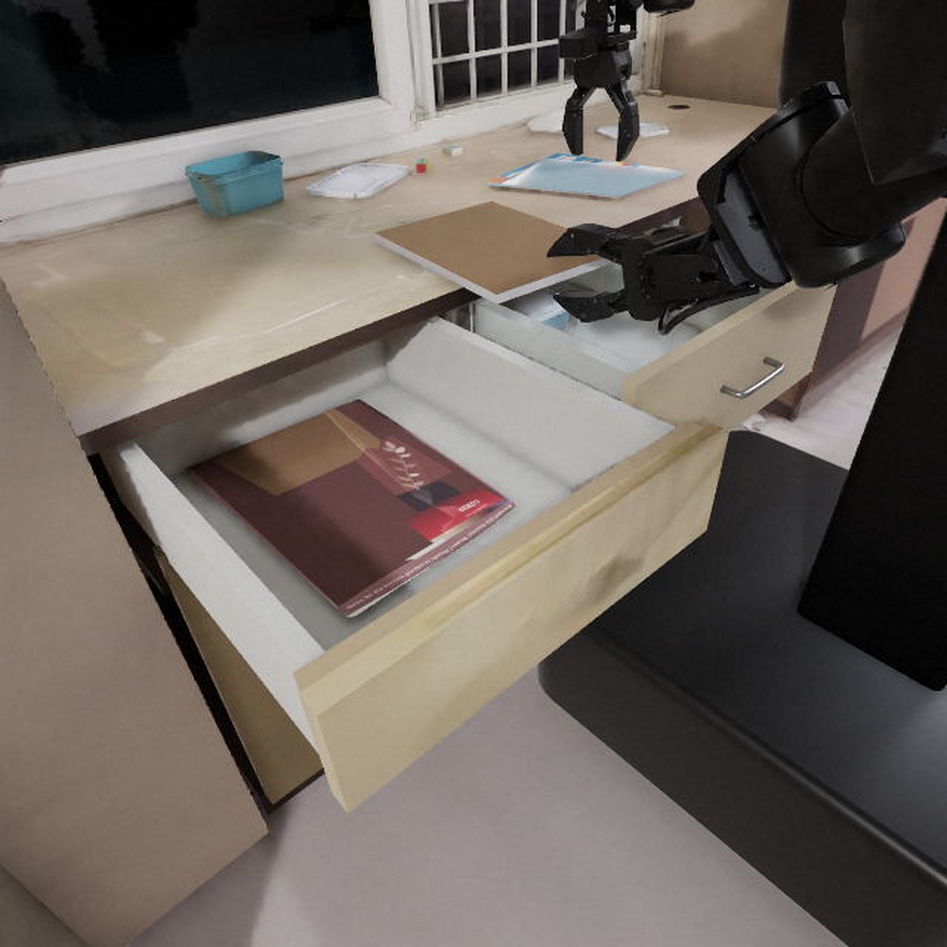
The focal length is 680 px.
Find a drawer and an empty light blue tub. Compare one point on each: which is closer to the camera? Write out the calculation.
Drawer: at (425, 650), depth ≈ 42.8 cm
Empty light blue tub: at (209, 179), depth ≈ 99.8 cm
Depths: 42.8 < 99.8
Answer: drawer
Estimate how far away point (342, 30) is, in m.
1.164
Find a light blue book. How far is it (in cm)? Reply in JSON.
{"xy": [583, 170], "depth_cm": 114.4}
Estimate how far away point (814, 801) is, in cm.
72.3
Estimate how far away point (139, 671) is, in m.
0.720
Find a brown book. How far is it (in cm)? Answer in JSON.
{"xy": [471, 246], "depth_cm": 86.9}
